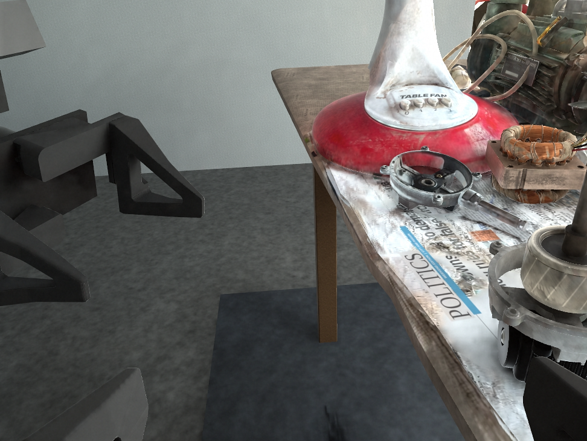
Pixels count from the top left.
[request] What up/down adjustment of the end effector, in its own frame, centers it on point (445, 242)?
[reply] 11.6 cm down
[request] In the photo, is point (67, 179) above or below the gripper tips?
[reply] above
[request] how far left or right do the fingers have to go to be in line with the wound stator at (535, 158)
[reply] 20.0 cm to the right
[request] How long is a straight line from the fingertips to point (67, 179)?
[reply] 26.9 cm
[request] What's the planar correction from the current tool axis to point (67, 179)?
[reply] 16.8 cm to the left, 3.1 cm down
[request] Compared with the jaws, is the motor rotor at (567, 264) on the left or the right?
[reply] right
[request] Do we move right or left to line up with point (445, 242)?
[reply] right
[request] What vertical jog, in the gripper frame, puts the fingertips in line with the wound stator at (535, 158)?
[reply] 6.0 cm down
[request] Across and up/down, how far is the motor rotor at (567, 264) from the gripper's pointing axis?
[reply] 12.1 cm to the right, 4.1 cm down
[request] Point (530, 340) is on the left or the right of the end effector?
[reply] right
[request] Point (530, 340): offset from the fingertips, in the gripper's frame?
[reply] 11.5 cm to the right, 9.3 cm down, 12.6 cm forward
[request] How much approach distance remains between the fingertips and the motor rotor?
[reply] 12.1 cm
